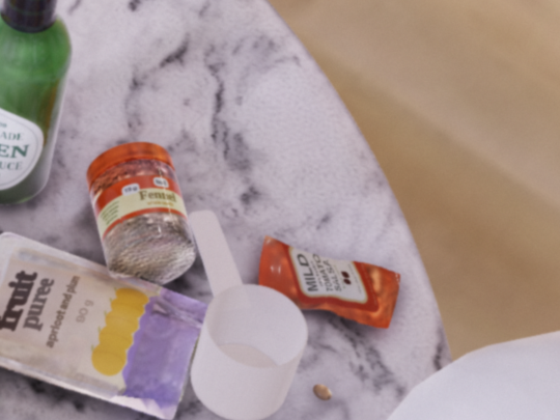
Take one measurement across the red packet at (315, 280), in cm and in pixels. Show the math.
Physical size ~ 6.9 cm
Edge pixels: (259, 265), (396, 302)
Apparent size = sqrt((396 - 259)**2 + (302 - 265)**2) = 142 px
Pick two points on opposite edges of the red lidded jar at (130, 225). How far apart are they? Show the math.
Physical size ~ 4.3 cm
Edge pixels: (99, 233), (186, 212)
Apparent size = sqrt((186 - 99)**2 + (233 - 212)**2) = 89 px
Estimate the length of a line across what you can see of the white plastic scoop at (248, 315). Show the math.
Physical size ~ 4.5 cm
Edge pixels: (205, 316), (302, 314)
Apparent size = sqrt((302 - 205)**2 + (316 - 314)**2) = 97 px
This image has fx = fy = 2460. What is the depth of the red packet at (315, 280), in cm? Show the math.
Depth = focal length * physical size / apparent size = 2460 * 6.9 / 142 = 119.5 cm
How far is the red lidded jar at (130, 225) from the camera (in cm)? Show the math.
Depth = focal length * physical size / apparent size = 2460 * 4.3 / 89 = 118.9 cm
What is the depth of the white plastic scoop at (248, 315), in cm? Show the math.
Depth = focal length * physical size / apparent size = 2460 * 4.5 / 97 = 114.1 cm
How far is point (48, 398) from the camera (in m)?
1.145
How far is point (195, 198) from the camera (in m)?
1.230
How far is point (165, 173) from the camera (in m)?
1.185
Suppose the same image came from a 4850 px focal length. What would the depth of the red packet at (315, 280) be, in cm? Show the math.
Depth = focal length * physical size / apparent size = 4850 * 6.9 / 142 = 235.7 cm
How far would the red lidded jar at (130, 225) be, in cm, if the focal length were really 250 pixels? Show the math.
Depth = focal length * physical size / apparent size = 250 * 4.3 / 89 = 12.1 cm
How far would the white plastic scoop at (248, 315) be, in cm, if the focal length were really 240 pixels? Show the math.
Depth = focal length * physical size / apparent size = 240 * 4.5 / 97 = 11.1 cm
